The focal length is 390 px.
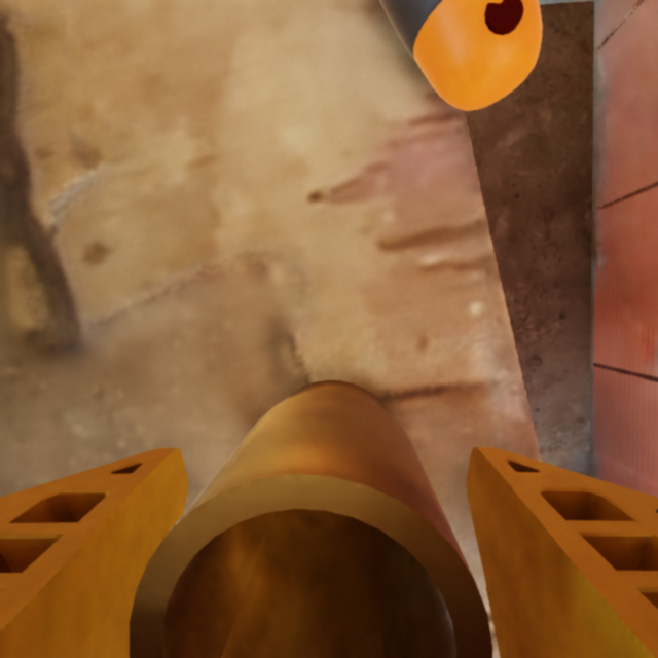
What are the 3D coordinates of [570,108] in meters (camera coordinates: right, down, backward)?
(0.463, -0.424, -0.749)

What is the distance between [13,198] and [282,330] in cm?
8.7

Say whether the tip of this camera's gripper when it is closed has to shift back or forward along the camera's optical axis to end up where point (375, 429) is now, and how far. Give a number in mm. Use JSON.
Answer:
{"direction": "back", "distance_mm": 27}

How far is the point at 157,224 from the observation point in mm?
111

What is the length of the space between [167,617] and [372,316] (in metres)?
0.08

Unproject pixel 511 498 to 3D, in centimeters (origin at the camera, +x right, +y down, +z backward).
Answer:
(3.3, 3.0, -7.0)

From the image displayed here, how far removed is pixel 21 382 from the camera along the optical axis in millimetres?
116

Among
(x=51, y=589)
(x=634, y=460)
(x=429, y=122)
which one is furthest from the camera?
(x=634, y=460)

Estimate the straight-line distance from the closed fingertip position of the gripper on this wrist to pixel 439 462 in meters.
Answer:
0.04

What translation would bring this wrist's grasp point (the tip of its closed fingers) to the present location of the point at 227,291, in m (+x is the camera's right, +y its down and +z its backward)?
(-0.028, -0.042, -0.018)

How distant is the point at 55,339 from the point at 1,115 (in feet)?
0.22

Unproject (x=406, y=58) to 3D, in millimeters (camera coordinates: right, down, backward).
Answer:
(21, -73, -105)

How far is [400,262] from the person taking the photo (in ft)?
0.35

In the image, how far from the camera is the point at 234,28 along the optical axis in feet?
0.35

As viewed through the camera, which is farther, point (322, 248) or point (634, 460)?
point (634, 460)

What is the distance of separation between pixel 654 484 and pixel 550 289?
366mm

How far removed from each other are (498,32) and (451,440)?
3.77 inches

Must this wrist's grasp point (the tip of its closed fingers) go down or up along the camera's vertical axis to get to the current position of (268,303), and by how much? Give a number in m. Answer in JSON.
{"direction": "up", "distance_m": 0.039}

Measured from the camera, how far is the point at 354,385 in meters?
0.11

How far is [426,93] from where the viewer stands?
10.5 cm

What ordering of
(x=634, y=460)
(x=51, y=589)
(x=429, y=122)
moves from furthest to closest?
(x=634, y=460)
(x=429, y=122)
(x=51, y=589)

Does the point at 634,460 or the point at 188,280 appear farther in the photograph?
the point at 634,460

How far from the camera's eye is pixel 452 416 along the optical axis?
4.32 inches

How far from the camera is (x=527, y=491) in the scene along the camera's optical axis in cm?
6.9

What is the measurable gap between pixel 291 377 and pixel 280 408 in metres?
0.03

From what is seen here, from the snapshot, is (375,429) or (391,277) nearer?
(375,429)

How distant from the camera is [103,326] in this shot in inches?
4.48
